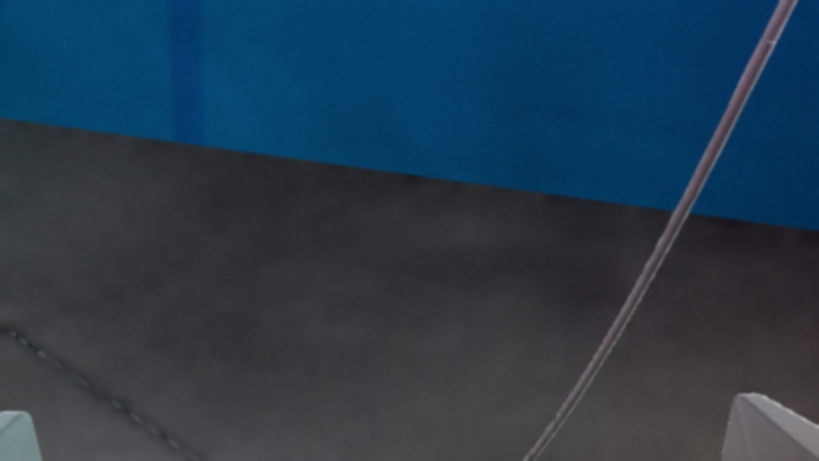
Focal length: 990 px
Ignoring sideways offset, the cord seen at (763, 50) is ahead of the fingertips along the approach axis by 21.5 centimeters.
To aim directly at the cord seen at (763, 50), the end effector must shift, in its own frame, down.
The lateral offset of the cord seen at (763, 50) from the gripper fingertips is 12.4 centimeters right.
